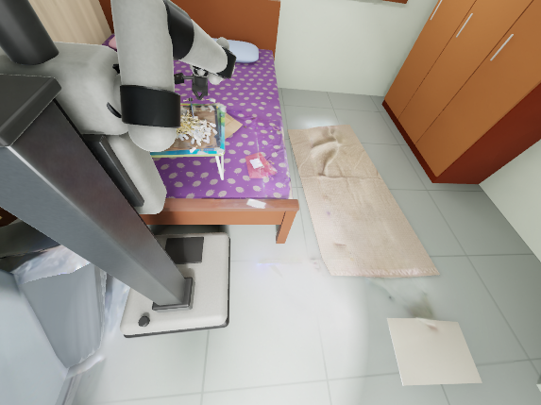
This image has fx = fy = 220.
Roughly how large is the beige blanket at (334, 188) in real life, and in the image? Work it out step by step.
Actual size ≈ 148.1 cm
Endpoints: (299, 129), (386, 277)
Apparent size = √((386 - 299)² + (277 - 129)²) = 172 px
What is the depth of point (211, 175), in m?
1.21
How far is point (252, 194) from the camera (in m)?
1.17
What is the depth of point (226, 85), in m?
1.78
